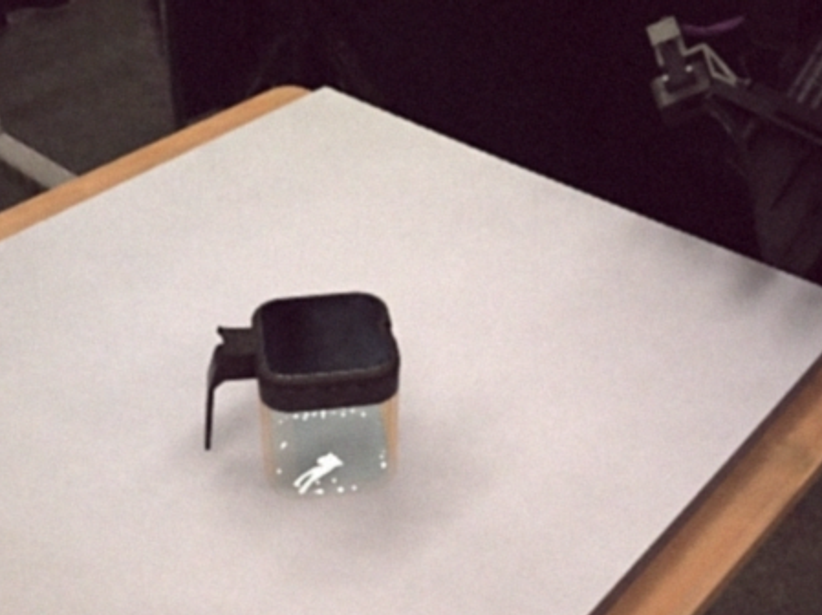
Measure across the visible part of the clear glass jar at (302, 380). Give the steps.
Physical size ≈ 11.2 cm
Edge pixels: (302, 296), (302, 499)
Apparent size = 499 - 296 = 203 px
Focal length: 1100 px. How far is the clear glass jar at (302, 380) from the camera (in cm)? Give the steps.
Distance = focal length × physical size / apparent size = 1100 × 11.2 / 203 = 60.7 cm
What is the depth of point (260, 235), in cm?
82.1
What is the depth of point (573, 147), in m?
2.007
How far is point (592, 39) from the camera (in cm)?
191.4
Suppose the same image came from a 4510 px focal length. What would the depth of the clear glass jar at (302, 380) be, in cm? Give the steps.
Distance = focal length × physical size / apparent size = 4510 × 11.2 / 203 = 248.8 cm
